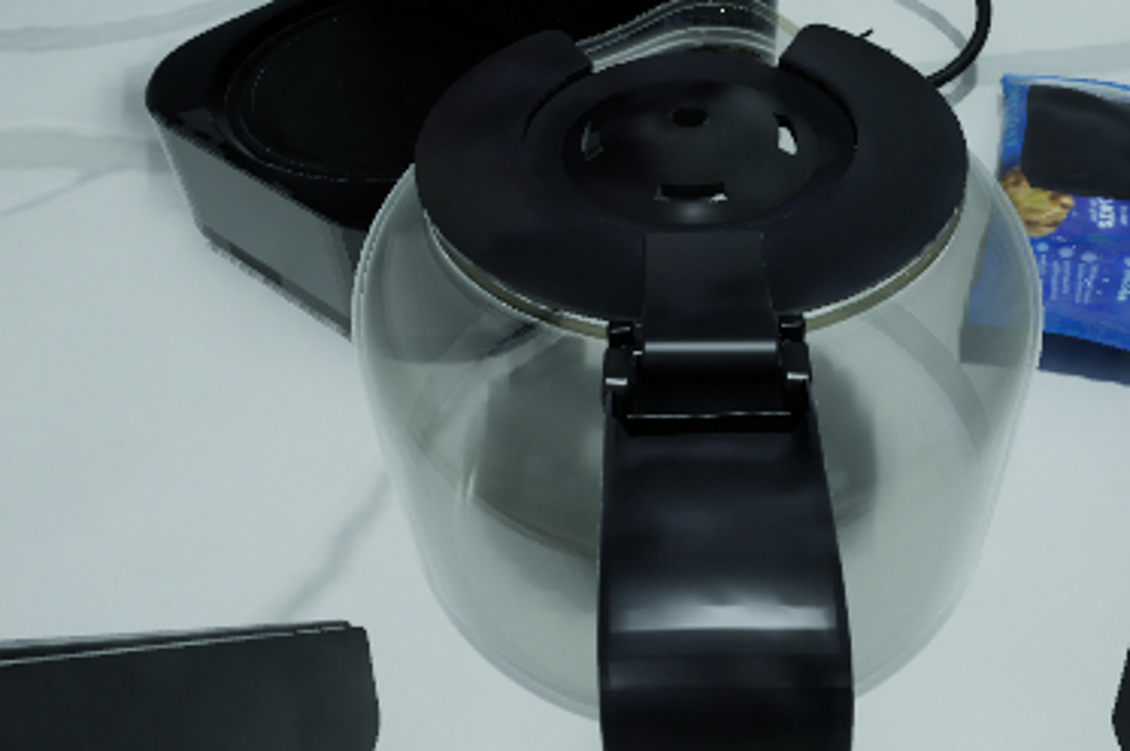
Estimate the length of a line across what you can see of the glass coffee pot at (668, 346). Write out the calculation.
Physical span ~ 13.0 cm
Edges: (569, 711), (797, 27)
Apparent span = sqrt((797 - 569)**2 + (711 - 27)**2) = 721 px
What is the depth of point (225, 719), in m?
0.06
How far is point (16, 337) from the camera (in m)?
0.29
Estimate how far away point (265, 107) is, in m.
0.30
